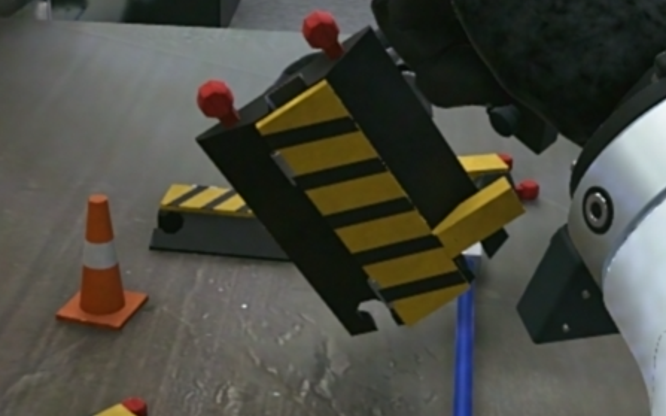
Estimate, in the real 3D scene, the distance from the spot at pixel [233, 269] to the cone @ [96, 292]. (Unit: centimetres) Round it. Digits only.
11
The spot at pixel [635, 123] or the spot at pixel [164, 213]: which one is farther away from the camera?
spot at pixel [164, 213]
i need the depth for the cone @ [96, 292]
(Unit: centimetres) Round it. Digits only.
83
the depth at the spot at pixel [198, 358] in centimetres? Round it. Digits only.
81
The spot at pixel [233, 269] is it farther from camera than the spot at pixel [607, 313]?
yes
